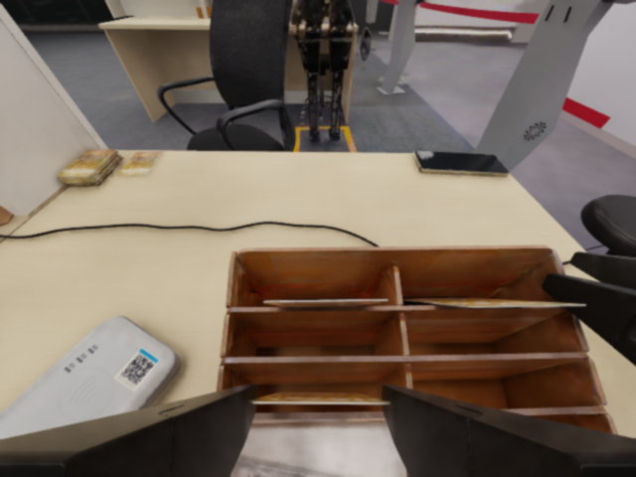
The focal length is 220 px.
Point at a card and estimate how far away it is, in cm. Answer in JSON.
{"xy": [301, 402], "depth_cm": 8.2}
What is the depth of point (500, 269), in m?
0.150
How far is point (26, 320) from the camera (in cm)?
23.4
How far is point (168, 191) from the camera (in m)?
0.378
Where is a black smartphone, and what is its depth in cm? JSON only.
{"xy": [450, 166], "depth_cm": 41.7}
